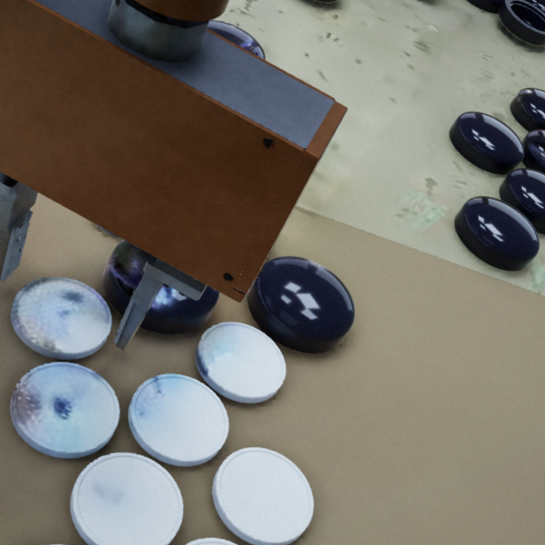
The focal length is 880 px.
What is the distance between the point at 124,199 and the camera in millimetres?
358

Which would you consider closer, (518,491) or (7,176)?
(7,176)

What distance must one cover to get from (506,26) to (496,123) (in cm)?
22.8

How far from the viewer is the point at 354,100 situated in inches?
27.92

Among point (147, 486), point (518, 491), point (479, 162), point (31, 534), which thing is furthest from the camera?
point (479, 162)

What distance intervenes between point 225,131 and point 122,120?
0.04 meters

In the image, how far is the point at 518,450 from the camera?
0.51m

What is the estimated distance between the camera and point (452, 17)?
0.89 meters

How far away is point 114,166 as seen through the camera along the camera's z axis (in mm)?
350

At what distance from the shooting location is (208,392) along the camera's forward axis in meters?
0.45

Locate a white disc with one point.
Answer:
[65,330]

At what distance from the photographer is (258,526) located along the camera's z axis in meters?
0.41

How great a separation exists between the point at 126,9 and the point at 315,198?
0.30 meters

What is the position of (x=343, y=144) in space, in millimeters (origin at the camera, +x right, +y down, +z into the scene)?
(53, -95, 659)

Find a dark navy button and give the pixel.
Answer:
(296, 320)

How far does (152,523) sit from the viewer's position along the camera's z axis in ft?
1.27

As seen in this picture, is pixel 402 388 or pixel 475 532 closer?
pixel 475 532

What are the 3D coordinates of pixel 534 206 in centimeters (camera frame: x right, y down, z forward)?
(19.9, -5.0, 67.1)

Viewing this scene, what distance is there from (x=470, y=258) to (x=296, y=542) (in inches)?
11.02
